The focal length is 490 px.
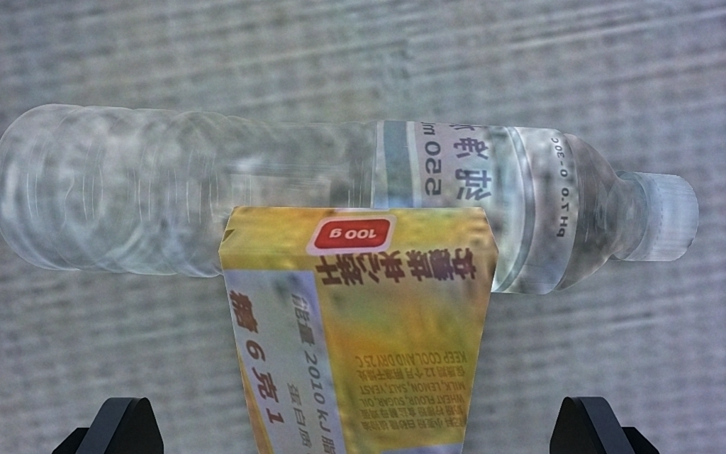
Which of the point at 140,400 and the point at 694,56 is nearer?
the point at 140,400

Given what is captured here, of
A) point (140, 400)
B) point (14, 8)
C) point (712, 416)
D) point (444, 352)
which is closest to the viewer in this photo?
point (140, 400)

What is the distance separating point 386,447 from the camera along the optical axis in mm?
167

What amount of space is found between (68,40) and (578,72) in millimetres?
201

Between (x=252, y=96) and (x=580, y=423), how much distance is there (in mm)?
160

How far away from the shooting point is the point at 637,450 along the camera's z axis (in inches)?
3.58

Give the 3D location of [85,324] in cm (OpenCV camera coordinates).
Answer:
(-11.7, 4.1, 20.6)

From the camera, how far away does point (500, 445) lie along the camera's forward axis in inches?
8.37

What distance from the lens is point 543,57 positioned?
193 millimetres

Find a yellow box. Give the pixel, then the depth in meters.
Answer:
(320, 313), 0.133 meters

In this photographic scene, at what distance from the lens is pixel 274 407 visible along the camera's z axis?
0.156 metres

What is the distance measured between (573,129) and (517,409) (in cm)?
12.0

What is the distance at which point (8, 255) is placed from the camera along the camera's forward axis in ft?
0.664

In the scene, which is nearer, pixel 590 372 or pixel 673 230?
pixel 673 230

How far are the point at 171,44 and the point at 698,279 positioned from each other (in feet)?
0.770

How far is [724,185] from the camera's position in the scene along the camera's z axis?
0.654 ft

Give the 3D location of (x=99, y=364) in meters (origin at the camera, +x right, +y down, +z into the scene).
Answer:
(-0.112, 0.059, 0.208)

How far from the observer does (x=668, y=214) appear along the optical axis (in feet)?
0.513
